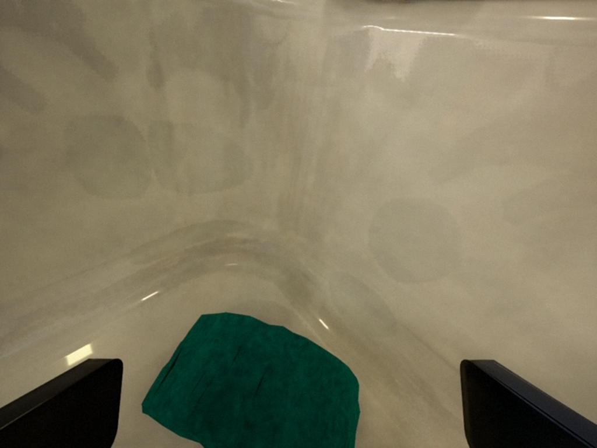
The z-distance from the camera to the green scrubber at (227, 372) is 0.070 m.
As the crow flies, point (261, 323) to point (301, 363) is 0.022 m.
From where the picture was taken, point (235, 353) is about 0.074 m away.
